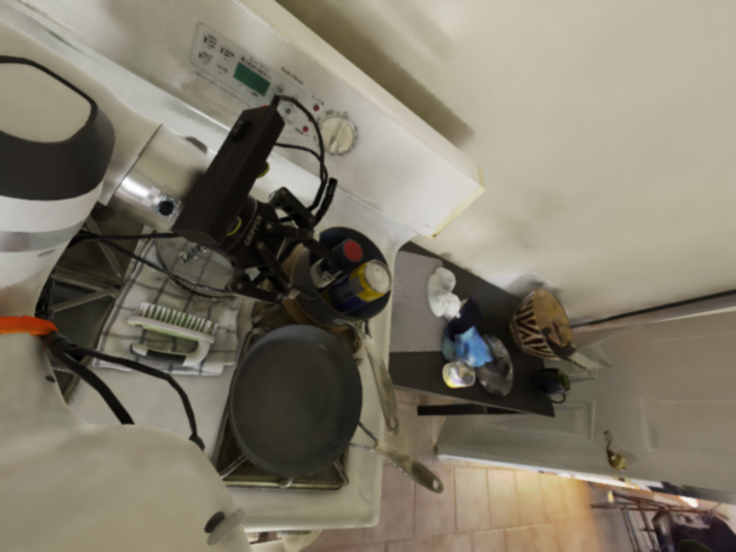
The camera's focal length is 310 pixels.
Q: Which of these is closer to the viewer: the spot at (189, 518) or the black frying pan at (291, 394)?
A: The spot at (189, 518).
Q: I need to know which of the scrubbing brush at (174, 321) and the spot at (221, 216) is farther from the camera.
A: The scrubbing brush at (174, 321).
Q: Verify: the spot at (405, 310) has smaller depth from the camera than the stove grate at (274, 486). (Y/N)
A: N.
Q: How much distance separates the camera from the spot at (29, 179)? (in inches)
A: 6.5 inches.
